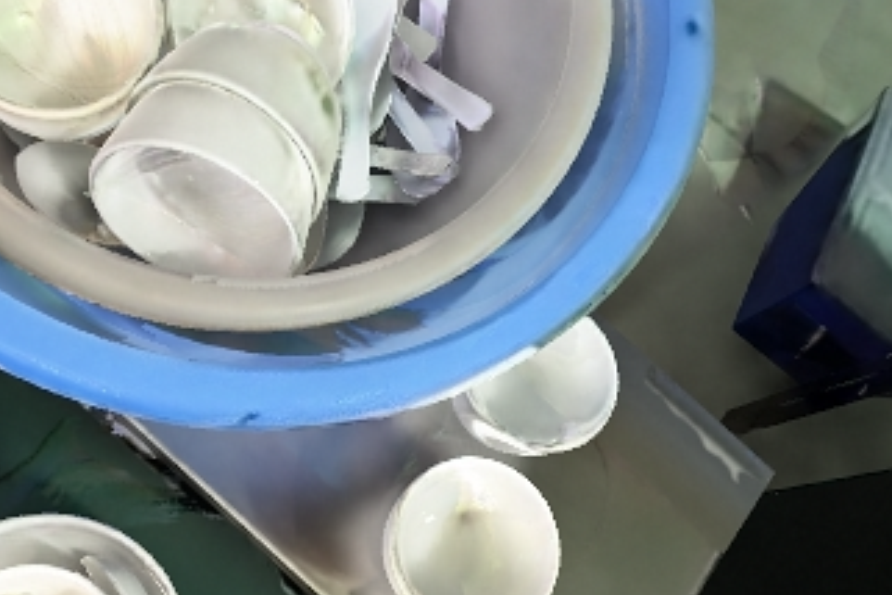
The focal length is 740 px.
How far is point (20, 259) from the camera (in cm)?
24.0
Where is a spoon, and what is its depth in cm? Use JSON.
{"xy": [451, 98], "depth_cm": 33.7}
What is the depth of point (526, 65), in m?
0.321
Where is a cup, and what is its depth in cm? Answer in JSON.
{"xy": [454, 526], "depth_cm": 33.6}
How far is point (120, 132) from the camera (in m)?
0.239
